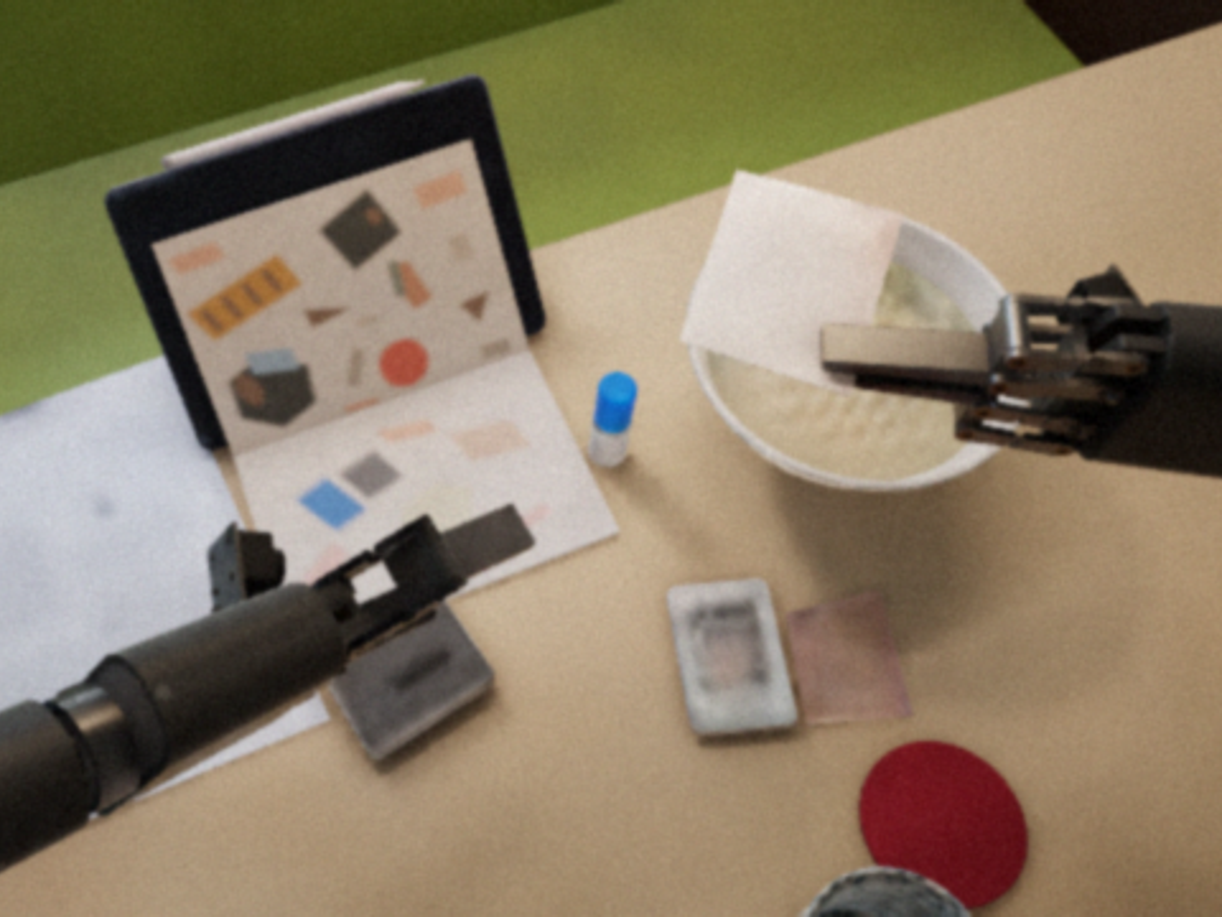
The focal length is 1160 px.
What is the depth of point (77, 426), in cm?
78.7
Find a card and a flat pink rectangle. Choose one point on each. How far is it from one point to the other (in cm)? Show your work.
Card: pixel (780, 291), depth: about 52.4 cm
Flat pink rectangle: pixel (841, 666), depth: about 69.7 cm
Offset in the image plane: about 21.7 cm
Depth offset = 69.7 - 52.4 = 17.3 cm
Straight-line distance = sqrt(offset in the image plane^2 + depth offset^2) = sqrt(21.7^2 + 17.3^2) = 27.8 cm
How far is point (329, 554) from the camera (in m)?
0.74
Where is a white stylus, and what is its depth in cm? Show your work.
Position in the image: (179, 161)
Edges: (163, 164), (424, 81)
Apparent size = sqrt((424 - 163)^2 + (164 - 81)^2) = 274 px
Physical size: about 17.2 cm
Depth = focal length * physical size / apparent size = 1160 * 17.2 / 274 = 72.8 cm
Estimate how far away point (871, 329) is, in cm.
50.2
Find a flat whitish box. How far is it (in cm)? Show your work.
Position in the image: (729, 655)
Edges: (718, 583), (745, 730)
Apparent size = sqrt((745 - 718)^2 + (730 - 583)^2) = 149 px
Physical size: about 9.1 cm
Depth = focal length * physical size / apparent size = 1160 * 9.1 / 149 = 70.8 cm
